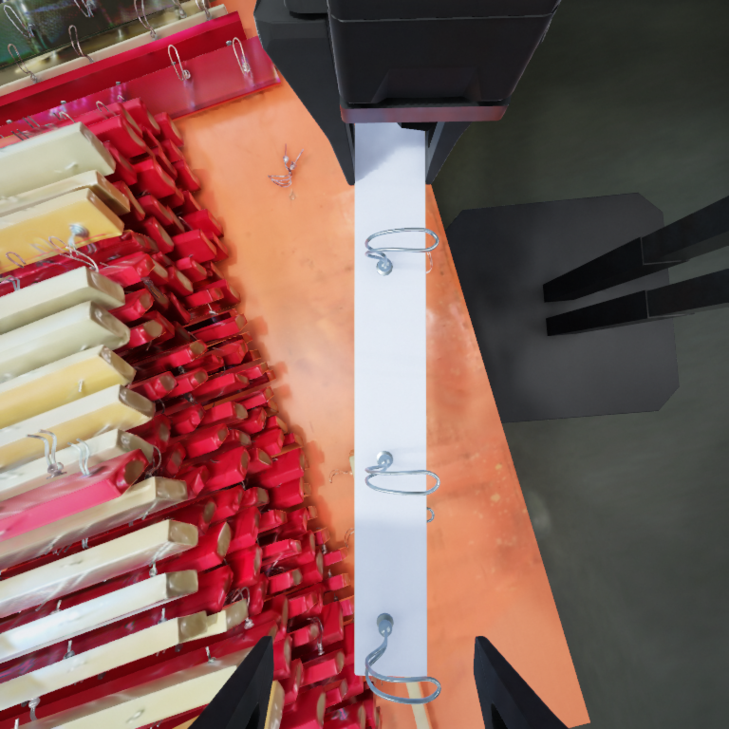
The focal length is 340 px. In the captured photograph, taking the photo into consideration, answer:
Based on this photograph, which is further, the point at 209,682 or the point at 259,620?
the point at 259,620

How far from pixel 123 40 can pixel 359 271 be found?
61.1 cm

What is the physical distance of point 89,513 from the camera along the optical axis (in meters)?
0.237

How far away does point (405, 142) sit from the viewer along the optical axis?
0.536 ft

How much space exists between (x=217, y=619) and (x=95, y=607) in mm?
88

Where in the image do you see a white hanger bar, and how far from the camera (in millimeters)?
(384, 386), 162 millimeters

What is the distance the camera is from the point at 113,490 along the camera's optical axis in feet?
0.699

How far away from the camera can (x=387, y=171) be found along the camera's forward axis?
0.536 feet

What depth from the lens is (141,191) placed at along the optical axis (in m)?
0.378

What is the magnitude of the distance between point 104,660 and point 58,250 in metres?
0.326

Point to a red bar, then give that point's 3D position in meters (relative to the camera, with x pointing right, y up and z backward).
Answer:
[82,496], at (-0.176, -0.083, -0.213)

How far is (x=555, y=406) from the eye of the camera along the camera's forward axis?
946 mm

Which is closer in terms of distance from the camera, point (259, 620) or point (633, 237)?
point (259, 620)

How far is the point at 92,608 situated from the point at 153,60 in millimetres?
629

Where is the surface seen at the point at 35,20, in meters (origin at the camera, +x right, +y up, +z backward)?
(-0.430, 0.450, -0.447)

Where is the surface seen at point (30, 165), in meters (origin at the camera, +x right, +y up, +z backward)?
(-0.286, 0.171, -0.293)

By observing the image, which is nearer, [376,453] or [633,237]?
[376,453]

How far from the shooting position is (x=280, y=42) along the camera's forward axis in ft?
0.310

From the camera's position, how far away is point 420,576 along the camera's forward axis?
15.9cm
